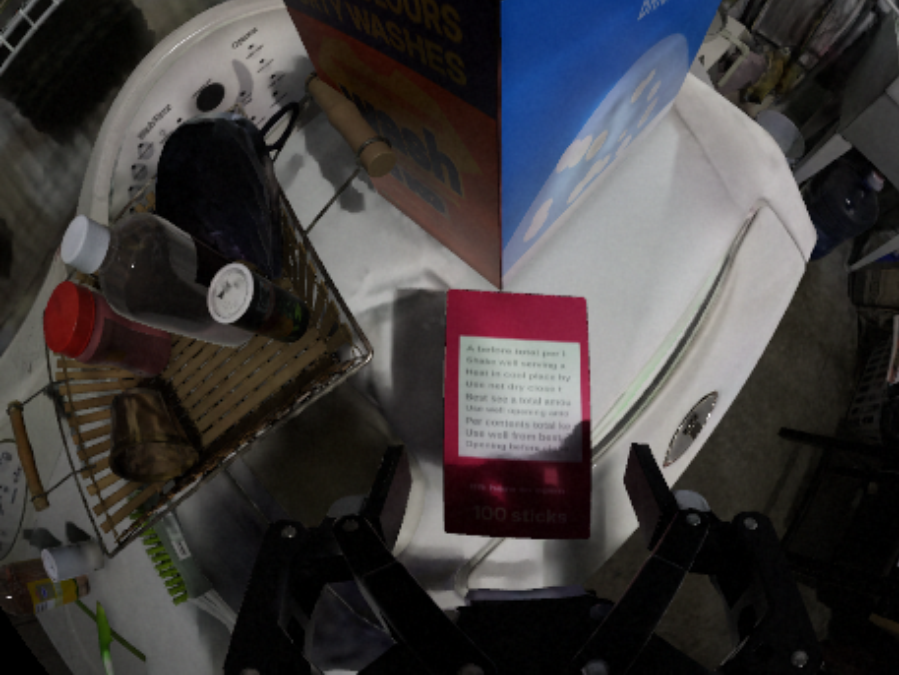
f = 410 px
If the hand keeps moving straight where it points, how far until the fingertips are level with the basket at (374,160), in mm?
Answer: 81 mm.
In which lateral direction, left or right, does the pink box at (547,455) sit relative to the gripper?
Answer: Right.
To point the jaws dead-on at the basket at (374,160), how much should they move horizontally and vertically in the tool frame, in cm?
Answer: Left by 7.3 cm, up by 11.2 cm.
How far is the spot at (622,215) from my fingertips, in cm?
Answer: 26.7 cm.
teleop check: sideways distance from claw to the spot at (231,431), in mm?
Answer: Left by 245 mm.
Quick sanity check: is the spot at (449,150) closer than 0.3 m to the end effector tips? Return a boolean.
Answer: True
